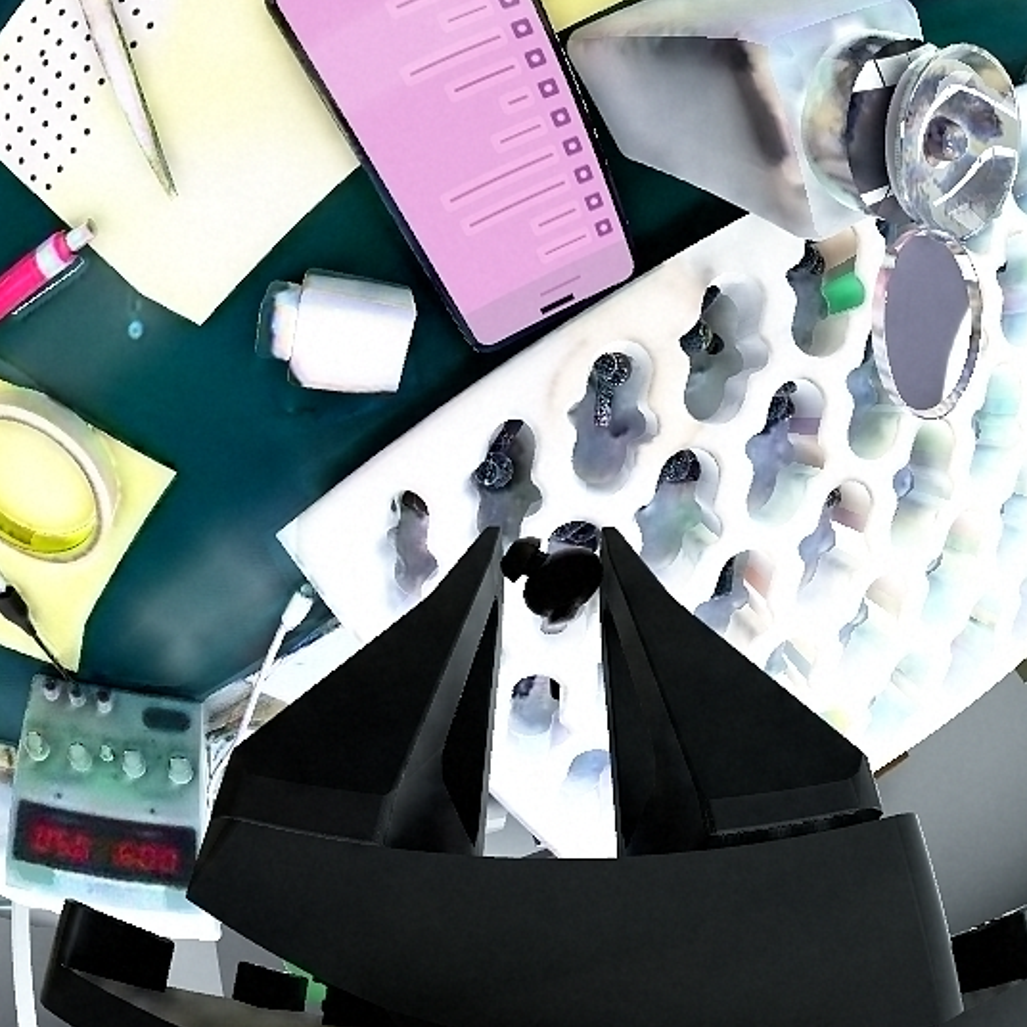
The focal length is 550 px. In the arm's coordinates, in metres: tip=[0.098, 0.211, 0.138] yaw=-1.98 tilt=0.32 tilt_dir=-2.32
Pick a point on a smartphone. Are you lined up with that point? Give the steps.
Smartphone: at (395, 8)
Spot straight below the gripper: (459, 323)
Error right in the image ≈ -0.012 m
Error up in the image ≈ 0.117 m
Image right, in the arm's axes = (cos(yaw), sin(yaw)) = (cos(-1.98), sin(-1.98)) = (-0.398, -0.917)
Image up, in the arm's axes = (-sin(yaw), cos(yaw)) = (0.917, -0.398)
Move = error right · image right + error up · image up = -0.012 · (-0.398, -0.917) + 0.117 · (0.917, -0.398) = (0.112, -0.036) m
New position = tip + move = (0.098, 0.211) + (0.112, -0.036) = (0.210, 0.175) m
Length of the move = √(0.112² + (-0.036)²) = 0.118 m
Lined up (within 0.02 m)? 0.118 ≥ 0.02, so no
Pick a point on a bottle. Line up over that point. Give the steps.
Bottle: at (763, 106)
Spot straight below the gripper: (459, 323)
Error right in the image ≈ 0.053 m
Error up in the image ≈ 0.087 m
Image right, in the arm's axes = (cos(yaw), sin(yaw)) = (cos(-1.98), sin(-1.98)) = (-0.398, -0.917)
Image up, in the arm's axes = (-sin(yaw), cos(yaw)) = (0.917, -0.398)
Move = error right · image right + error up · image up = 0.053 · (-0.398, -0.917) + 0.087 · (0.917, -0.398) = (0.059, -0.083) m
New position = tip + move = (0.098, 0.211) + (0.059, -0.083) = (0.157, 0.128) m
Length of the move = √(0.059² + (-0.083)²) = 0.102 m
Lined up to begin with (within 0.02 m)? 0.102 ≥ 0.02, so no
